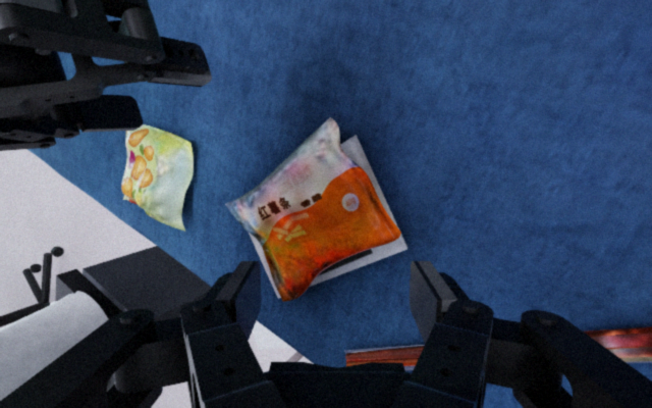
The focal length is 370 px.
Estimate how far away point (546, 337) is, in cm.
9.4
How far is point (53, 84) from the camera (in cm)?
15.5
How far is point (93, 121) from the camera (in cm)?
22.8
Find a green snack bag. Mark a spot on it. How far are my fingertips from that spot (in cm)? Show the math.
Where the fingertips would meet: at (335, 284), depth ≈ 15.3 cm
Green snack bag: at (166, 183), depth ≈ 36.3 cm
Forward = object depth - fingertip depth = 36.3 - 15.3 = 21.0 cm
Right of the fingertips ≈ -15.9 cm
Down from the fingertips ≈ -5.3 cm
Distance = sqrt(forward^2 + right^2 + down^2) = sqrt(21.0^2 + (-15.9)^2 + (-5.3)^2) = 26.9 cm
